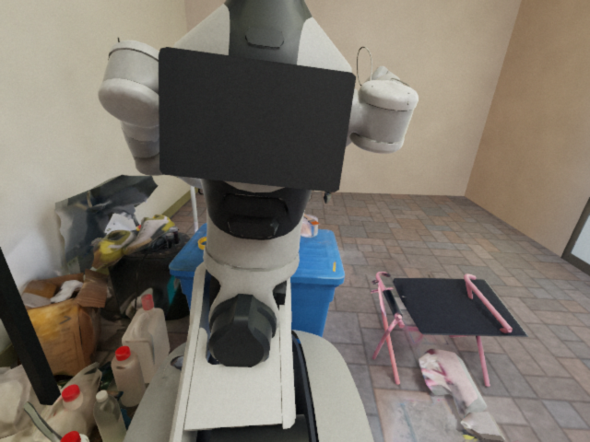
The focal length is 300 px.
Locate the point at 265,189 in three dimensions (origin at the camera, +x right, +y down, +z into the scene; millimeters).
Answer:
(-51, -56, 535)

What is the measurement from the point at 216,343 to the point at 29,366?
0.560 metres

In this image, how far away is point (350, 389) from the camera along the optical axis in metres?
0.842

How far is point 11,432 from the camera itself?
3.096 feet

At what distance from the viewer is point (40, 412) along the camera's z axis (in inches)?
40.29

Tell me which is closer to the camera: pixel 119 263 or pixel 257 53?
pixel 257 53

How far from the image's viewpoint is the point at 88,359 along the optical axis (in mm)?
1240

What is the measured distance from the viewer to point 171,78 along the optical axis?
0.413 metres

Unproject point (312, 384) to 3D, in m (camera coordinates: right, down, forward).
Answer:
(0.046, 0.445, 0.822)

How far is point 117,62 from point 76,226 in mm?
1141

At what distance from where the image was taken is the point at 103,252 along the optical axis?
4.244 ft

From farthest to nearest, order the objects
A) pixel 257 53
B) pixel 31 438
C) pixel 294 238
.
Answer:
pixel 31 438 → pixel 294 238 → pixel 257 53

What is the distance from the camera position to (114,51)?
54.4 centimetres

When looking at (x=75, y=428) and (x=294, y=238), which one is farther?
(x=75, y=428)

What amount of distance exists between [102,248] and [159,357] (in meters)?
0.521

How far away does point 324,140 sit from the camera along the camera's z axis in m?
0.449

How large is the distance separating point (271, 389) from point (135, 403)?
2.696 ft

